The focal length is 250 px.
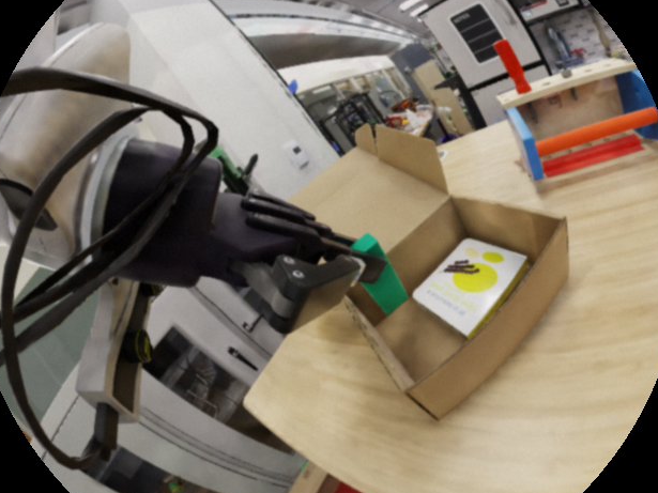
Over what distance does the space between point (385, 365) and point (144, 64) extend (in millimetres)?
1441

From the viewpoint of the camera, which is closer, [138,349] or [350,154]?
[138,349]

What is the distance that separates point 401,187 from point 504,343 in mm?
225

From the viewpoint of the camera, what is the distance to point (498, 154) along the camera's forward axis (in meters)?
0.382

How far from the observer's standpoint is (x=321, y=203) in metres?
0.362

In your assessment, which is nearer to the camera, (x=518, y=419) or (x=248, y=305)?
(x=518, y=419)

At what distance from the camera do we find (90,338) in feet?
0.269

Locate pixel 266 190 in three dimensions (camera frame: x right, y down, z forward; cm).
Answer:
(-24.7, -22.1, 94.2)

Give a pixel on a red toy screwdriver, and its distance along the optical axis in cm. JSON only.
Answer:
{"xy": [514, 62], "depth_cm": 19.2}

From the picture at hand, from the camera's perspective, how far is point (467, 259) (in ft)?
0.792

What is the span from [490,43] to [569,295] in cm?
73.9

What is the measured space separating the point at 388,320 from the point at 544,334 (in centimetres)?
17.1

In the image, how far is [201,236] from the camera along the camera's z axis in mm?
95

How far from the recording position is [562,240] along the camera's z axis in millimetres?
128

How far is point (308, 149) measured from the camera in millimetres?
1142

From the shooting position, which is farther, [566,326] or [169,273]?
[566,326]

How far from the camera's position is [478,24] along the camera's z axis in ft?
1.320

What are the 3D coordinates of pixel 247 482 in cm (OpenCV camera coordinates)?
(-32.7, 96.8, 63.6)
